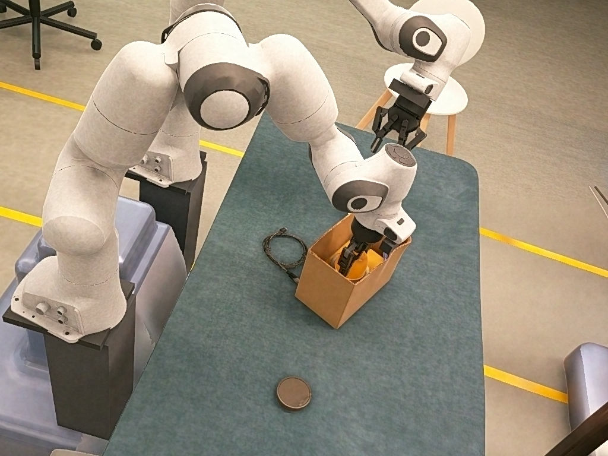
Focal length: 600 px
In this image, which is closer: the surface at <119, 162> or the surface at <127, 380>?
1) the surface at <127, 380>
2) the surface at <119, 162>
2
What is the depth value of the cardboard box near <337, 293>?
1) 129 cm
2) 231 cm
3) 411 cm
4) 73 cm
1
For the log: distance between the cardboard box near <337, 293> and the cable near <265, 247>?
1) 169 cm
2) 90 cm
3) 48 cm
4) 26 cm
4
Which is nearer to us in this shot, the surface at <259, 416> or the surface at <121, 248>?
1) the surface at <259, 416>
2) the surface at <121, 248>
1
